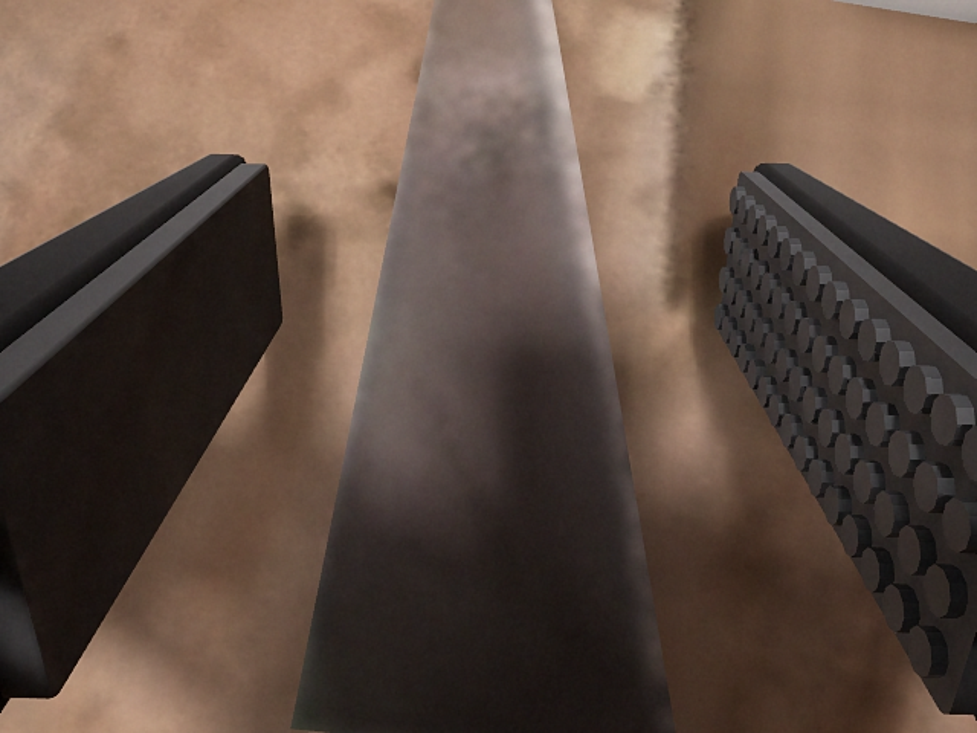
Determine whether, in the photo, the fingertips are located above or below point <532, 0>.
below
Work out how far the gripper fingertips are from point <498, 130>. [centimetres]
~2 cm
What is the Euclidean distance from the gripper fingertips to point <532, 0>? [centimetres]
~4 cm
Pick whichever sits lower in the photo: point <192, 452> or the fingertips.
point <192, 452>
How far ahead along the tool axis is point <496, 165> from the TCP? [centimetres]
~1 cm
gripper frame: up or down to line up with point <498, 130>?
up
